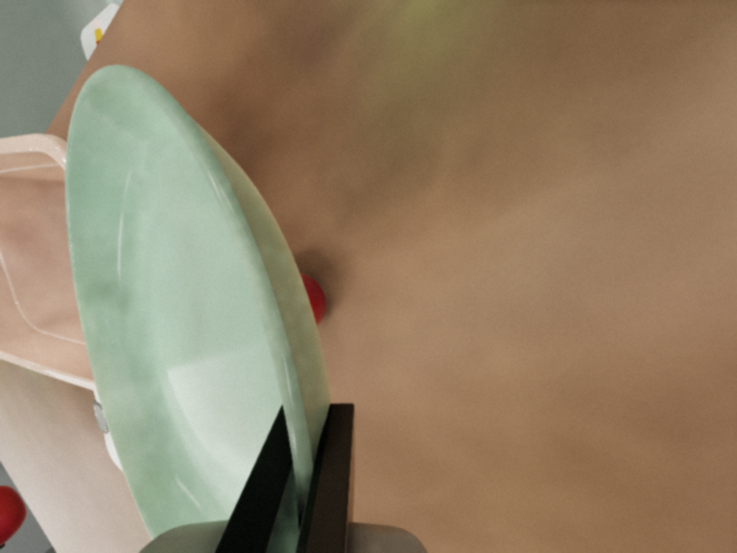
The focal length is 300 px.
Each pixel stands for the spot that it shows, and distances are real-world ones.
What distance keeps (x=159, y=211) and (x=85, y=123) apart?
1.52 inches

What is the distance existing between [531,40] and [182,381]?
32.4cm

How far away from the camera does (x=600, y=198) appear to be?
0.769 ft

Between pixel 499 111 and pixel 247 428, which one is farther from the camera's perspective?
pixel 499 111

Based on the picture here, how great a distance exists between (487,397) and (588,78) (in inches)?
11.17

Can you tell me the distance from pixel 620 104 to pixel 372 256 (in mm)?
226

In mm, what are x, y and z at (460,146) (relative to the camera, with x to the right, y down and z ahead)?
(79, -112, 261)

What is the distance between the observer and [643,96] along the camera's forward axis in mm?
211

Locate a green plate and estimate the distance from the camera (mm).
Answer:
(228, 337), 116 mm

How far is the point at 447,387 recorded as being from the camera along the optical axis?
321mm

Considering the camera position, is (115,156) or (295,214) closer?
(115,156)

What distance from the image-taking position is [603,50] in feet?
0.70

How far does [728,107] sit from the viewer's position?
19.8cm

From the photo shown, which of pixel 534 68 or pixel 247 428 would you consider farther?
pixel 534 68

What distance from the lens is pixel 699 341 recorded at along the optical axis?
0.23 m

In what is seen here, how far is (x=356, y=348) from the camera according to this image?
0.35 metres

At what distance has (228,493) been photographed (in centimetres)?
13.7

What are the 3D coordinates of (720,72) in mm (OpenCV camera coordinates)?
(228, -132, 196)
